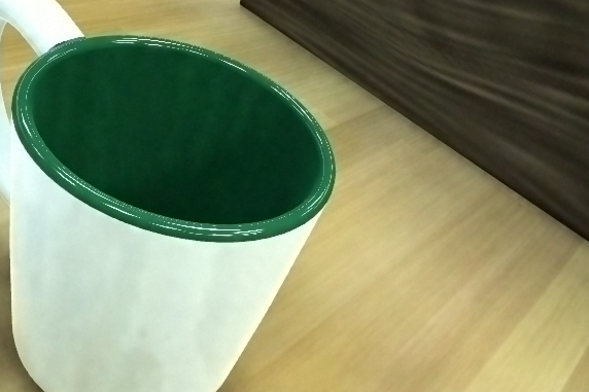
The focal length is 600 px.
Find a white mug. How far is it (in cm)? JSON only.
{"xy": [133, 283], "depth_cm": 12.0}
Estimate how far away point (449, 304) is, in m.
0.248
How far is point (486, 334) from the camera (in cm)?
24.1
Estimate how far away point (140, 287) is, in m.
0.120
